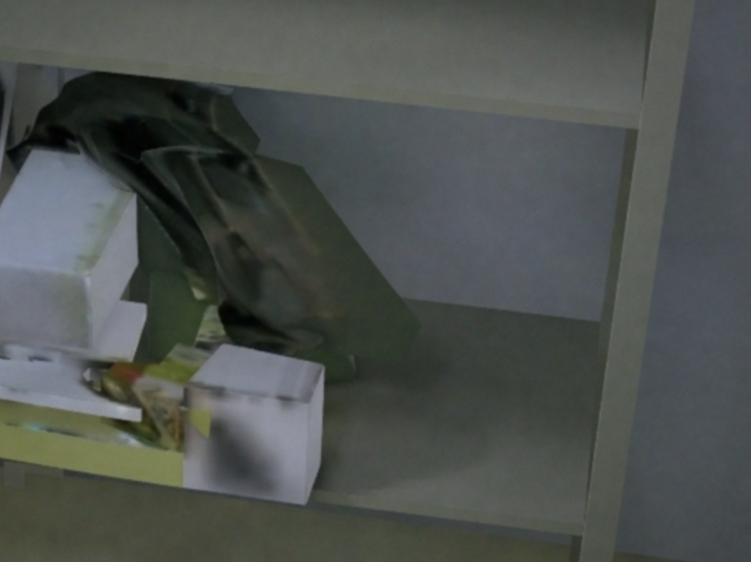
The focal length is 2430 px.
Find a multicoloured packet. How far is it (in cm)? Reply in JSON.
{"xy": [160, 393], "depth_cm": 315.4}
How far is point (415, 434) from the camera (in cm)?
331.3
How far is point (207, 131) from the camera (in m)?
3.293
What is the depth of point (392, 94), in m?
2.847
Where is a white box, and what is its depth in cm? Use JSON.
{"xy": [55, 280], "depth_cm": 318.4}
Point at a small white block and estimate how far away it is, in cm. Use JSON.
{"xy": [251, 430], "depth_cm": 313.2}
